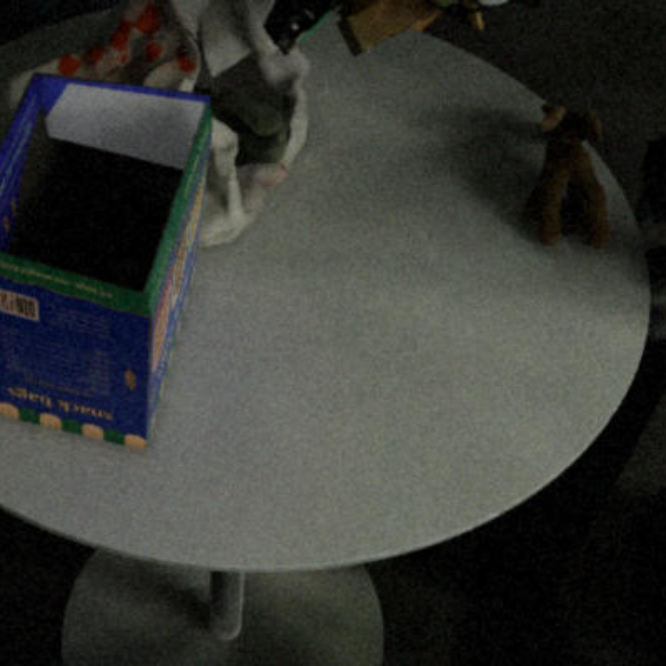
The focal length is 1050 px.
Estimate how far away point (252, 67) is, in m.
1.384
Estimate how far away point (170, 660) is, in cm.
195.5
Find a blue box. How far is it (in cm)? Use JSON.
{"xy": [99, 250], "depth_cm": 113.9}
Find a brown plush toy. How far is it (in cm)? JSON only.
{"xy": [590, 203], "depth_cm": 119.5}
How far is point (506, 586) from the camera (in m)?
2.137
